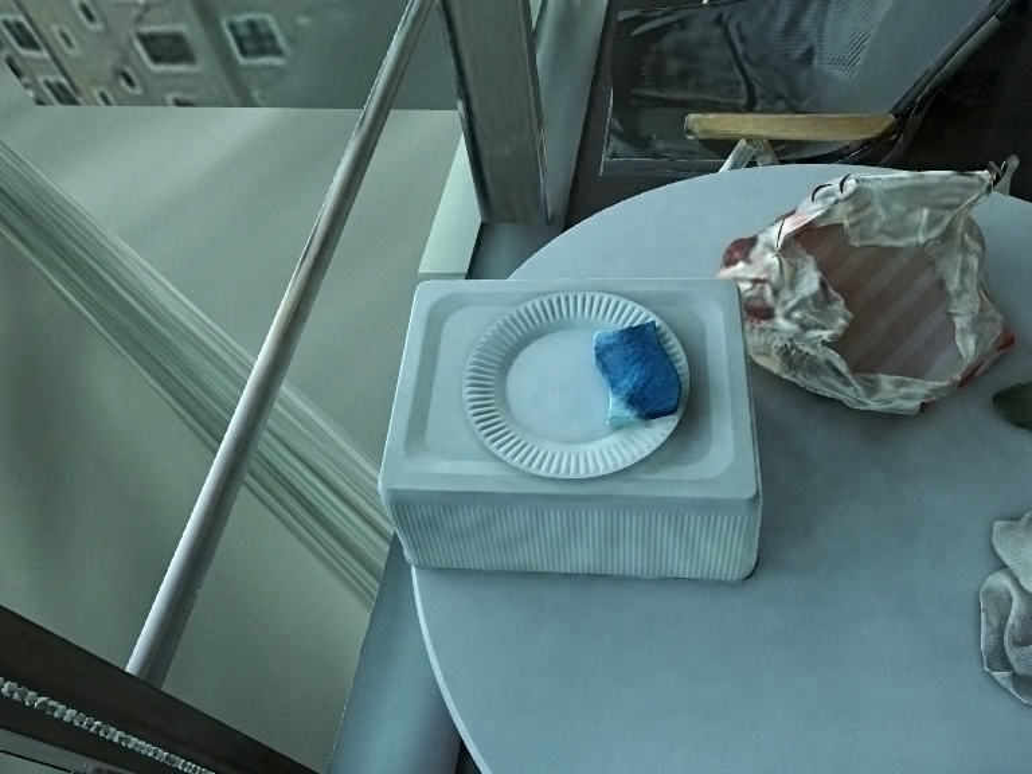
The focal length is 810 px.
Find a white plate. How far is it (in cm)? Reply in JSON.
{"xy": [532, 351], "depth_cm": 84.5}
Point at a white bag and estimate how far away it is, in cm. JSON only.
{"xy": [859, 258], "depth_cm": 106.4}
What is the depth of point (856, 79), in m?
1.730
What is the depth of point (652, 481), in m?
0.741
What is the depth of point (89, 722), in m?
0.290
